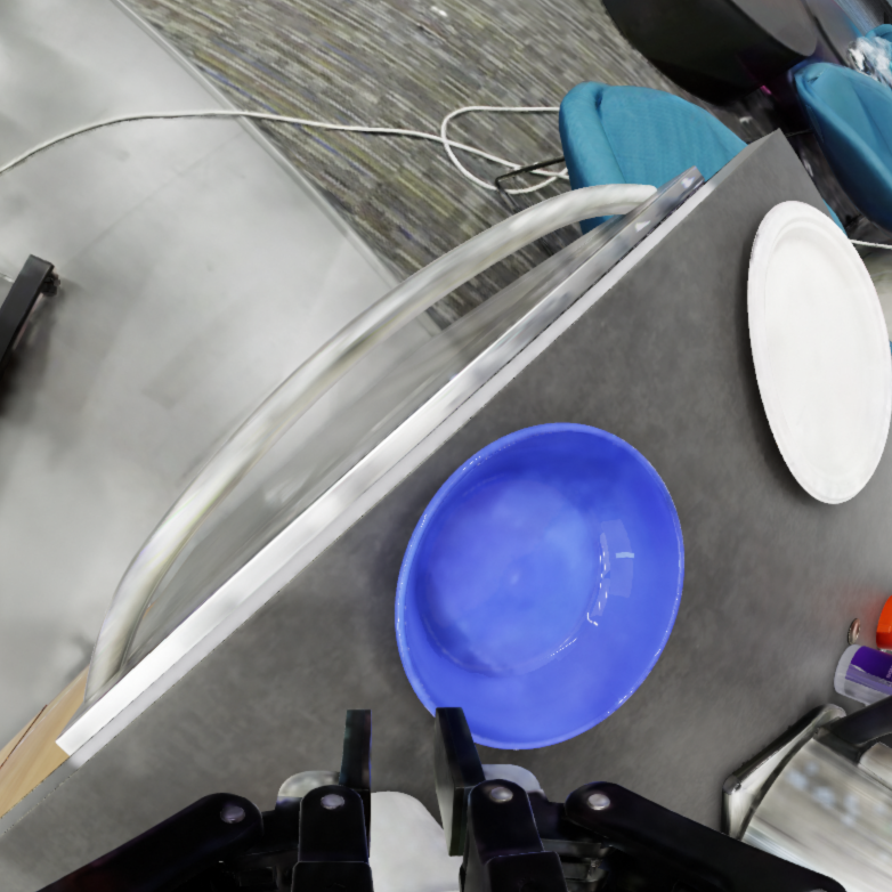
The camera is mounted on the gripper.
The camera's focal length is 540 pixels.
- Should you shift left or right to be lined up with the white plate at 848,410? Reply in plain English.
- With the gripper as reference, the white plate at 848,410 sits to the right.
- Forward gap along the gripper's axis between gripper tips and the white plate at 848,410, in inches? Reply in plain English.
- The forward offset of the white plate at 848,410 from the gripper's fingertips along the gripper's axis is 7.4in.
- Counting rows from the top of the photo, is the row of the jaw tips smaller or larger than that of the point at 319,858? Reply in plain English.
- The row number is smaller for the jaw tips.
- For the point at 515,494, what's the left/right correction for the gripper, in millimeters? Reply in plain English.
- To be in line with the point at 515,494, the fingertips should slide 59mm to the right.
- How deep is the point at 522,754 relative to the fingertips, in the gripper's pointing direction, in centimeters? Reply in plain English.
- Along where the gripper points, the separation between its tips and the point at 522,754 is 11.8cm.
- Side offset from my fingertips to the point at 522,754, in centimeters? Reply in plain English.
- To line the gripper up with the point at 522,754, it needs to move 7.3cm to the right.
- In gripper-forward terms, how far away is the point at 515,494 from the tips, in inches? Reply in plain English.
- Along the tool axis, the point at 515,494 sits beyond the tool tip by 4.6in.
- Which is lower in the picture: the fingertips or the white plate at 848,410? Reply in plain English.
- The fingertips are lower in the picture.
